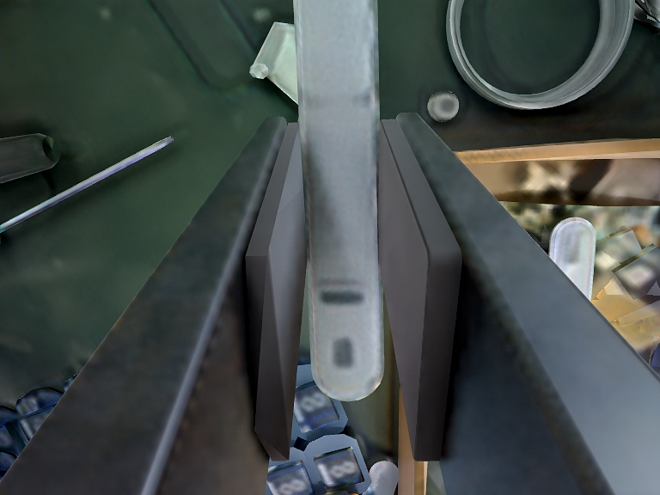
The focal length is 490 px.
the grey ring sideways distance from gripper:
Right: 9.2 centimetres.
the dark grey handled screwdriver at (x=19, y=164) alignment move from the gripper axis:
Left: 10.6 centimetres and down: 1.7 centimetres.
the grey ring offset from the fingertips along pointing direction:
8.7 centimetres.
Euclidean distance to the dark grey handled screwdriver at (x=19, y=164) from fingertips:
12.6 centimetres.
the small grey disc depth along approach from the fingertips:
8.4 centimetres.
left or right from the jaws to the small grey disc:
Right.
